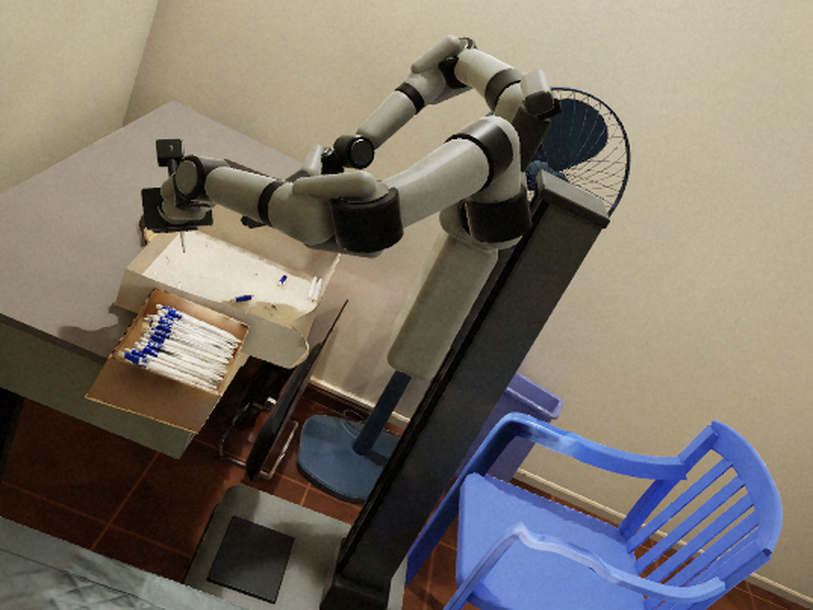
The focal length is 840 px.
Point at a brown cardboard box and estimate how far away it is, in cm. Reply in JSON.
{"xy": [123, 379], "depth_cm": 123.6}
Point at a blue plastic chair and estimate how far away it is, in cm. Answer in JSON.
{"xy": [526, 532], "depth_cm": 164.3}
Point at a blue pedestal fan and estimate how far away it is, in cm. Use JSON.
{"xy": [345, 459], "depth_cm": 246.9}
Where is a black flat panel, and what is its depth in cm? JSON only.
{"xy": [261, 450], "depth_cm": 214.4}
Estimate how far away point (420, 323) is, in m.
1.448
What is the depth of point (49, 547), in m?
1.302
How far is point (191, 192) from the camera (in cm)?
116.6
